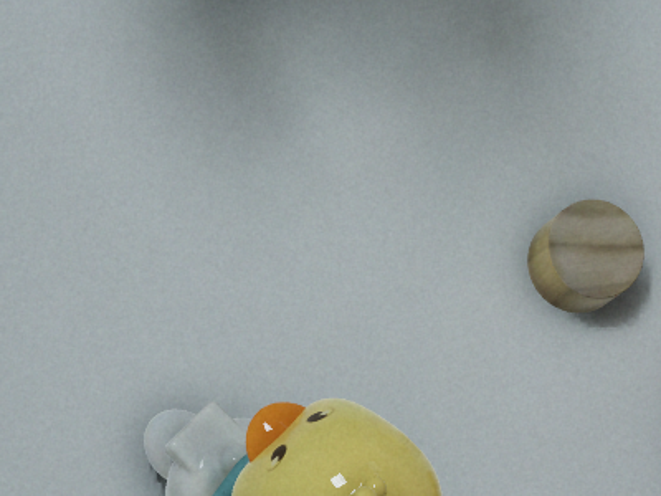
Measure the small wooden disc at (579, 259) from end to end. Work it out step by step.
Physical size: about 3.7 cm
Edge pixels: (537, 290), (634, 221)
Size in the image = sqrt((634 - 537)^2 + (290 - 221)^2) = 119 px
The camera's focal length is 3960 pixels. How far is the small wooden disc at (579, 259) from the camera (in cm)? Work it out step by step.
Distance from the camera = focal length * physical size / size in the image = 3960 * 3.7 / 119 = 123.1 cm
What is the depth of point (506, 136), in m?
1.24
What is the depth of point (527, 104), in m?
1.24
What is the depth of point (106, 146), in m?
1.20
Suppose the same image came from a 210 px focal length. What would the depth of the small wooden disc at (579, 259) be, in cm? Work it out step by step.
Distance from the camera = focal length * physical size / size in the image = 210 * 3.7 / 119 = 6.5 cm
